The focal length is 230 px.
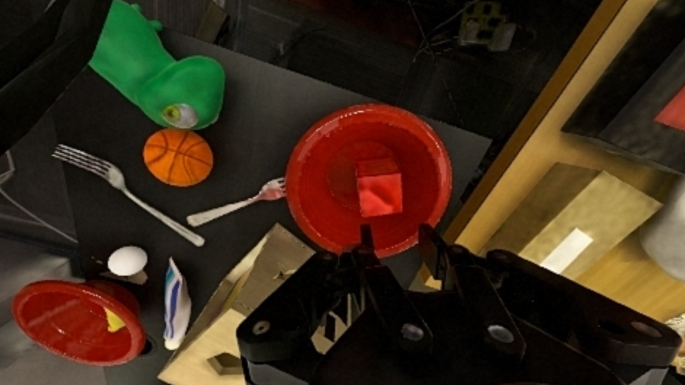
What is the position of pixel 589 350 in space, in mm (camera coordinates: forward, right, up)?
(72, 79, -51)

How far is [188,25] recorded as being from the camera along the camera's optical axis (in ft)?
2.78

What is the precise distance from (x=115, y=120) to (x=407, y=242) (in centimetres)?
36.6

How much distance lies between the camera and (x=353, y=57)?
876mm

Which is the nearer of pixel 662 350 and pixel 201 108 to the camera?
pixel 662 350

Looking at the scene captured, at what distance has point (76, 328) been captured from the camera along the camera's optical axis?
377 mm

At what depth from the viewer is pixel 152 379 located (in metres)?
0.47

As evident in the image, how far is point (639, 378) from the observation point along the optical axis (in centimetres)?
6.4

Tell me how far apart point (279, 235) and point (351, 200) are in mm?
106

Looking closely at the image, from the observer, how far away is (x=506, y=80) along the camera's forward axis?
35.29 inches

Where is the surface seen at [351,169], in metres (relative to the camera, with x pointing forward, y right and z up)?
(0.288, 0.012, 0.028)

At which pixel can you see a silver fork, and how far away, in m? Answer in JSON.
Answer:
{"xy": [196, 219], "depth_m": 0.318}

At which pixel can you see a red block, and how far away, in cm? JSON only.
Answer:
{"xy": [382, 193], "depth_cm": 24.8}

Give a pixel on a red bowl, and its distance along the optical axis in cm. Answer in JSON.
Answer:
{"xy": [82, 325], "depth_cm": 38.2}

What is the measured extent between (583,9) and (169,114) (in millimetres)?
1284

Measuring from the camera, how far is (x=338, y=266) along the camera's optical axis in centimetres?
11.9

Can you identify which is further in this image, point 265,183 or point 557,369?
point 265,183

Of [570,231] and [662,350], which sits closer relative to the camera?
[662,350]

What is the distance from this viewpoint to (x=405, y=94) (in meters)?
0.92

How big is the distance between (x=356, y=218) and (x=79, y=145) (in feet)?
1.14

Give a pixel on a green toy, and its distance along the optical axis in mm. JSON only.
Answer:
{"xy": [136, 66], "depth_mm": 202}

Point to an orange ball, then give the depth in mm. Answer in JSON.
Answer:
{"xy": [179, 148], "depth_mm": 230}
